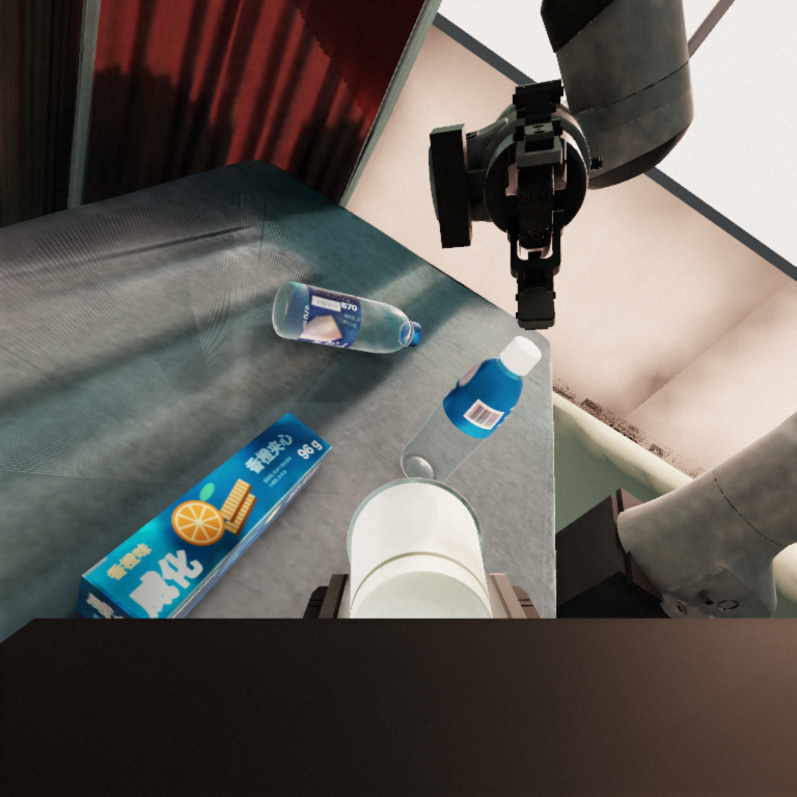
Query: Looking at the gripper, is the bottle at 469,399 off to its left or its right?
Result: right
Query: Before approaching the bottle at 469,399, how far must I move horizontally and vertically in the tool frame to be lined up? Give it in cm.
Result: right: 5.8 cm / up: 5.8 cm
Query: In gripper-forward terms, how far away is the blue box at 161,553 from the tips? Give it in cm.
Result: 10.0 cm
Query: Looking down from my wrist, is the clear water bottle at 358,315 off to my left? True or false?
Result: true
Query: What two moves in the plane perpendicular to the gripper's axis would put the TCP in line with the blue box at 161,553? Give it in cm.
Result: left: 16.1 cm / down: 2.7 cm
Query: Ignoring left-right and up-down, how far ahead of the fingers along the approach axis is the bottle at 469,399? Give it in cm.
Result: 24.4 cm
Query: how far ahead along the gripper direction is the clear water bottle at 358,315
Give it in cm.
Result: 39.4 cm
